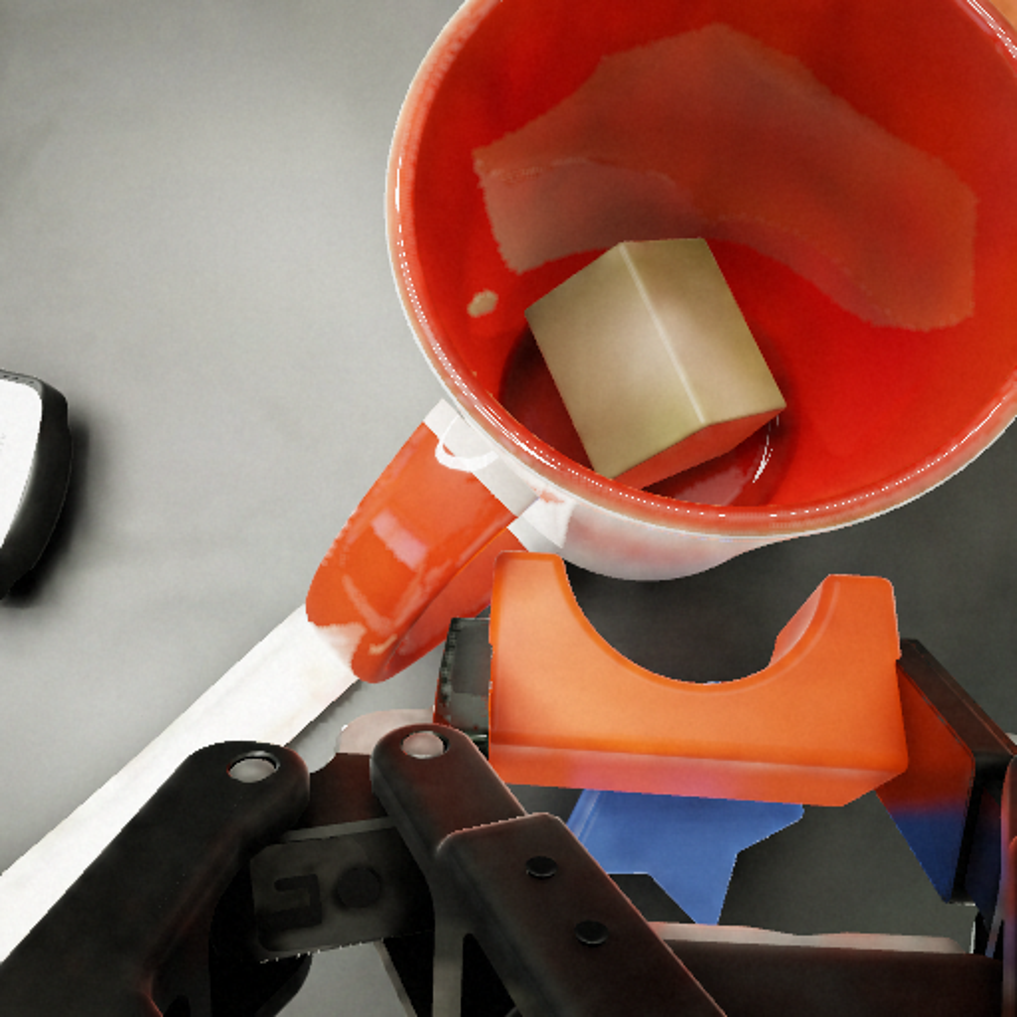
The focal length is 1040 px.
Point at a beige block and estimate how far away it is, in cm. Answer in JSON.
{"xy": [632, 310], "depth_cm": 19.9}
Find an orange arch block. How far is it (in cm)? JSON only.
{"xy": [668, 727], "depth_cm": 14.6}
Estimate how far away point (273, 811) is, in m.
0.106
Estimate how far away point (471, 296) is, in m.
0.178
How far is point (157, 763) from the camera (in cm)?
22.5
